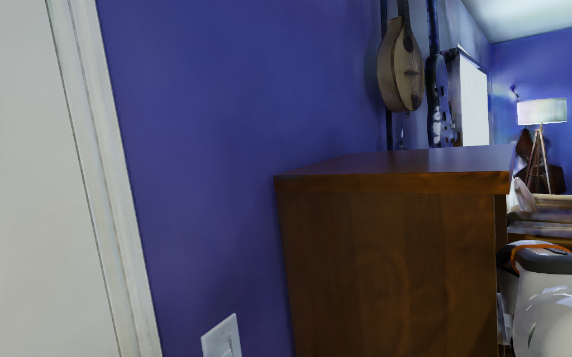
<question>Looking at this photo, what's the depth of the light wood mandolin at (x=406, y=66) in cm? Roughly is fine. Just the number.</question>
<answer>110</answer>
<question>Looking at this photo, what's the depth of the black guitar at (x=436, y=82) in cm? Roughly is fine. Just the number.</question>
<answer>122</answer>
<question>Looking at this photo, what's the depth of the spot at (x=356, y=58) in cm? Roughly is fine. Just the number.</question>
<answer>108</answer>
<question>Looking at this photo, what's the depth of the spot at (x=463, y=150) in cm? Roughly is fine. Just the number.</question>
<answer>72</answer>
<question>Looking at this photo, what's the depth of the spot at (x=458, y=332) in cm? Roughly is fine. Just the number.</question>
<answer>52</answer>
<question>Looking at this photo, what's the depth of the spot at (x=190, y=38) in cm? Roughly is fine. Just the number.</question>
<answer>54</answer>
<question>Out of the spot at (x=476, y=161) and the spot at (x=477, y=194), which is closer in?</question>
<answer>spot at (x=477, y=194)</answer>
<question>how about the spot at (x=375, y=271), is it farther than 100 centimetres from the camera</question>
<answer>No.</answer>
